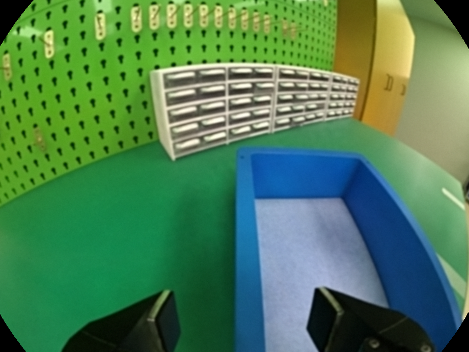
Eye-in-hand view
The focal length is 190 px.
Operator: I'm trying to aim at the white drawer cabinet at (207, 89) — tell me the sideways and up/down shift.
Robot: Correction is 6.8 cm to the left and 28.8 cm up.
Operator: Going 17 cm along the direction the fingers point: short of the white drawer cabinet at (207, 89) still? Yes or no?
Robot: Yes
Operator: Pixel (229, 281) left of the gripper? Yes or no?
Robot: Yes
Operator: How far should the end effector advance along its axis to be level with pixel (370, 263)?
Robot: Roughly 13.9 cm.
Operator: In this wrist-cam shot, is pixel (417, 251) on the left or the right side of the fingers?
Robot: My answer: right.
Operator: Does the TCP fall short of pixel (417, 251) after 2.3 cm along its heading? Yes or no?
Robot: Yes
